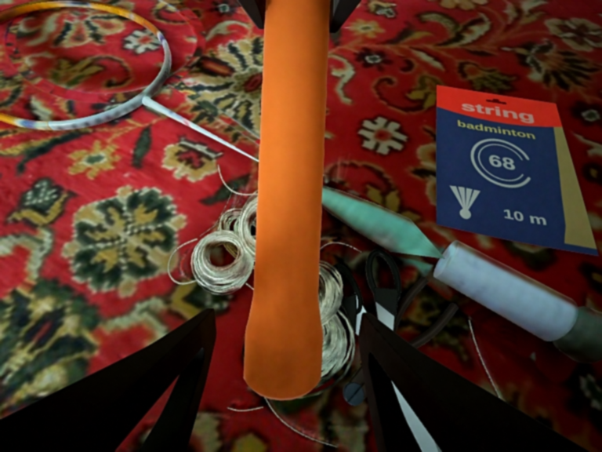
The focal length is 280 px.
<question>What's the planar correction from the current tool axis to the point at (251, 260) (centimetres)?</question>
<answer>The in-plane displacement from the gripper axis to the point at (251, 260) amounts to 2.9 centimetres to the left and 2.0 centimetres down.</answer>
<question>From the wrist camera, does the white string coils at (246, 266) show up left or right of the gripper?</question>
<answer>For the white string coils at (246, 266), it's left.</answer>
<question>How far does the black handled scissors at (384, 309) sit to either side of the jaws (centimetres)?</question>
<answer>Around 6.4 centimetres to the right.</answer>
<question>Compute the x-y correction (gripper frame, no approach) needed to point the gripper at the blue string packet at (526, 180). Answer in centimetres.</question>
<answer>The gripper should go 21.1 centimetres to the right and 2.0 centimetres up.</answer>
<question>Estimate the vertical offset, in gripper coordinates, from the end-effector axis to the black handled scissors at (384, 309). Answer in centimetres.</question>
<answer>The TCP, moving up or down in the gripper's frame to center on the black handled scissors at (384, 309), needs to go 4.8 centimetres down.</answer>
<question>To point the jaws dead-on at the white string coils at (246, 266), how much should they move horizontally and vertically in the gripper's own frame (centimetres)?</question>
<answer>The in-plane displacement from the gripper axis to the white string coils at (246, 266) amounts to 3.2 centimetres to the left and 2.1 centimetres down.</answer>
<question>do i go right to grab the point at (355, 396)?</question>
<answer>yes</answer>
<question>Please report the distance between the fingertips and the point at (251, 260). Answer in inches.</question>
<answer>The point at (251, 260) is 3.7 inches away.</answer>
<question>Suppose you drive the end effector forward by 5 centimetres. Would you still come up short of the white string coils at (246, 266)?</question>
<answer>yes</answer>
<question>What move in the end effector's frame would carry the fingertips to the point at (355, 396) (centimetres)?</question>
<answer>The fingertips will meet the point at (355, 396) after a gripper-frame move of 3.9 centimetres to the right, 8.4 centimetres down and 3.0 centimetres forward.</answer>
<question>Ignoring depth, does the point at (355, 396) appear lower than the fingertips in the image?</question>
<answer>Yes.</answer>
